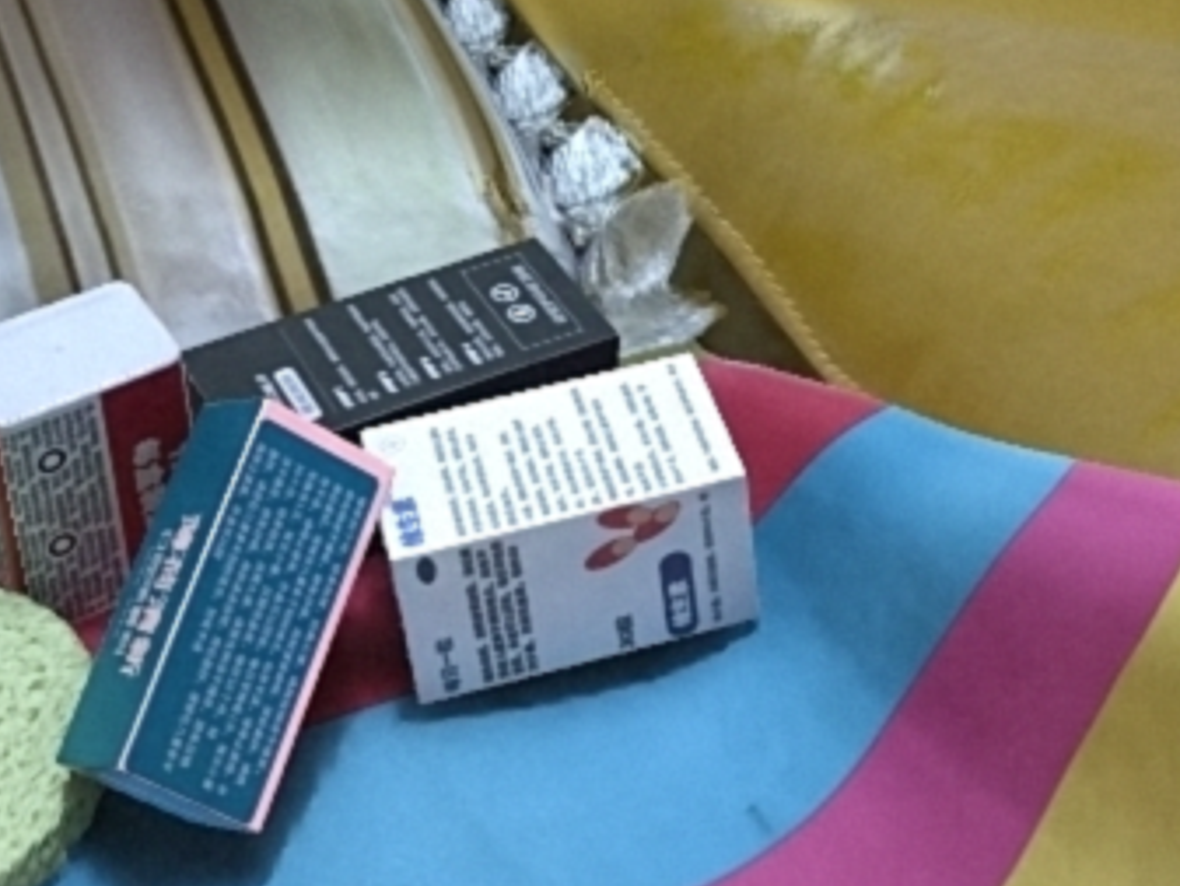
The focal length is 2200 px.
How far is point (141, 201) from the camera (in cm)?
48.2
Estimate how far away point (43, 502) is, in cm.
41.6
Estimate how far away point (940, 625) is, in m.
0.390
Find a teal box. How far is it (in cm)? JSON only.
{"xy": [288, 530], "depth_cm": 39.4}
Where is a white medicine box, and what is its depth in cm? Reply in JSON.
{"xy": [593, 509], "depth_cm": 40.2}
